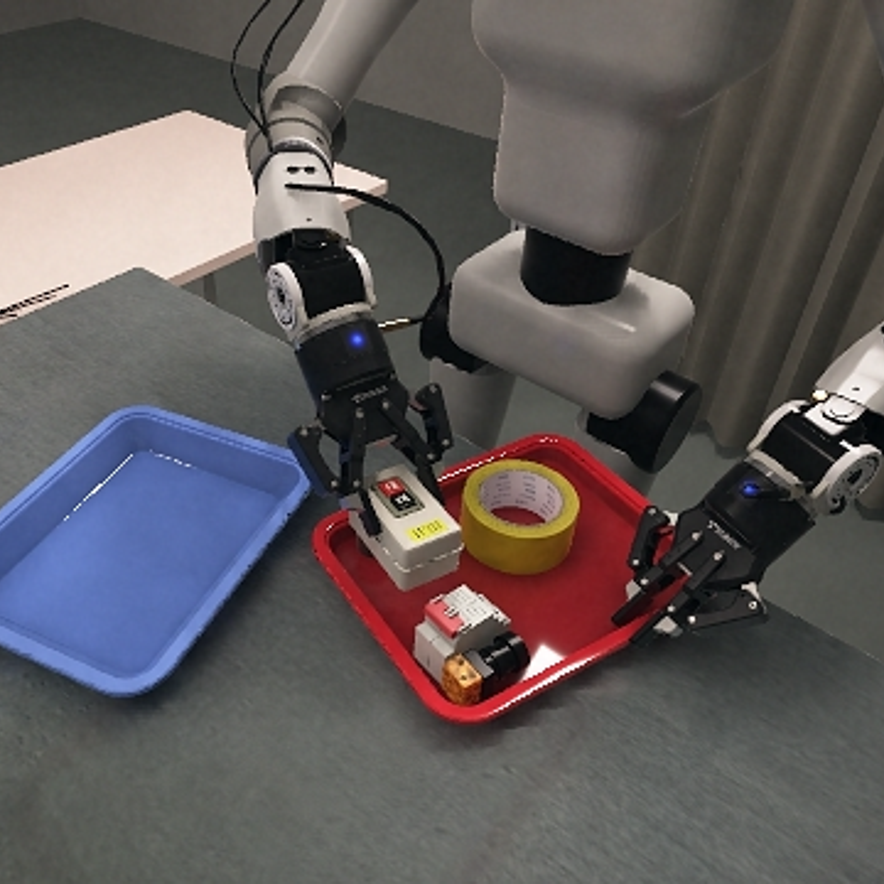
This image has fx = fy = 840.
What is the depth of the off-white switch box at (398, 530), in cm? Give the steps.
Actual span ≈ 6.9 cm
Opposite edges: (371, 552), (436, 502)
Apparent span = √((436 − 371)² + (552 − 502)²) = 82 px
Depth = focal length × actual span ÷ apparent span = 840 × 6.9 ÷ 82 = 70.7 cm
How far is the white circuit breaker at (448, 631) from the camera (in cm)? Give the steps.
Actual span ≈ 7.9 cm
Opposite edges: (416, 657), (489, 601)
Apparent span = √((489 − 416)² + (657 − 601)²) = 92 px
Depth = focal length × actual span ÷ apparent span = 840 × 7.9 ÷ 92 = 72.1 cm
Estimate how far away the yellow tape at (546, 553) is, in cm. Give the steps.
Actual span ≈ 10.5 cm
Opposite edges: (461, 504), (574, 529)
Apparent span = √((574 − 461)² + (529 − 504)²) = 116 px
Depth = focal length × actual span ÷ apparent span = 840 × 10.5 ÷ 116 = 76.0 cm
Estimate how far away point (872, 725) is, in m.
0.68
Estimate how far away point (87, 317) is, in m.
1.16
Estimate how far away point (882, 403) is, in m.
0.65
